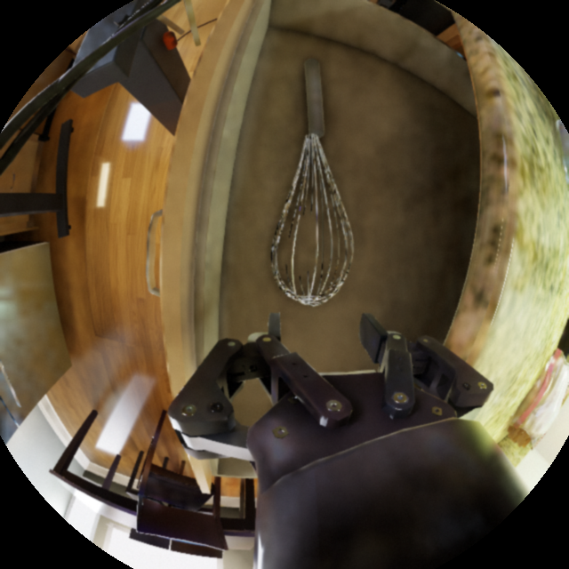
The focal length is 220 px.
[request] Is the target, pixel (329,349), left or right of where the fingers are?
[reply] Right
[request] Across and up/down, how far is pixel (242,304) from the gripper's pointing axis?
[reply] 7.5 centimeters left; 1.9 centimeters down
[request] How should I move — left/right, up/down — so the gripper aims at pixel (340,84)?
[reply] 4.5 centimeters right; 26.1 centimeters up
